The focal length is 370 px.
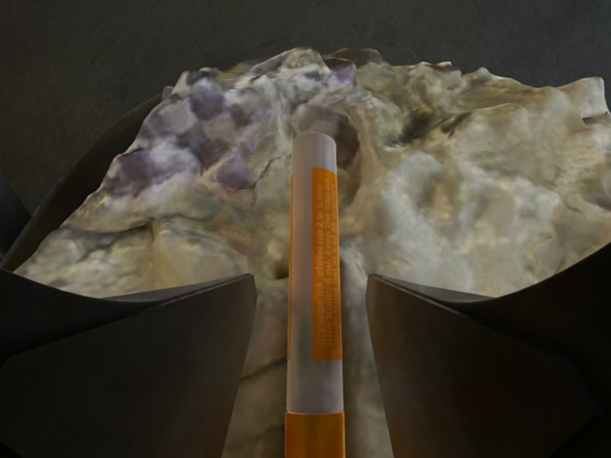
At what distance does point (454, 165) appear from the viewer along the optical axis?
0.168m

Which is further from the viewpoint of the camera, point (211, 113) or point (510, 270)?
point (211, 113)

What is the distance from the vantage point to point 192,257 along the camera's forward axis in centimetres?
14.0

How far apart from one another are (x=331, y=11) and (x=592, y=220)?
51.48 inches

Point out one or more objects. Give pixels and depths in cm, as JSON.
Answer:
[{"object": "orange marker", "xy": [319, 374], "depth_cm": 10.4}, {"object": "patterned cloth", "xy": [230, 122], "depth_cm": 18.3}]

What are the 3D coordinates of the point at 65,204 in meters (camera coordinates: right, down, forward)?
(-0.129, -0.013, 0.204)

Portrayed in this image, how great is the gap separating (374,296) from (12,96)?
4.891ft

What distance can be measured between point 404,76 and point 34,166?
1203mm

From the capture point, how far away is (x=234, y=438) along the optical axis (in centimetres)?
12.3

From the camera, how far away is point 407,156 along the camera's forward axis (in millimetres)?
164

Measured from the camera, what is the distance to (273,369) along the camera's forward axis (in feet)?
0.410

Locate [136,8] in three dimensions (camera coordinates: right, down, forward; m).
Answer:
(-0.576, -0.757, 1.284)

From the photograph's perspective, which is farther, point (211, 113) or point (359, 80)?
point (359, 80)

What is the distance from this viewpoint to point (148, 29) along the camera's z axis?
1.251 m

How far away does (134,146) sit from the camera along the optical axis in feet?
0.574

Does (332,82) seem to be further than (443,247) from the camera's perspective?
Yes

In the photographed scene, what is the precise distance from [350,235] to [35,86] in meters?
1.430

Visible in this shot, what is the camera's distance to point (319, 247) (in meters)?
0.117
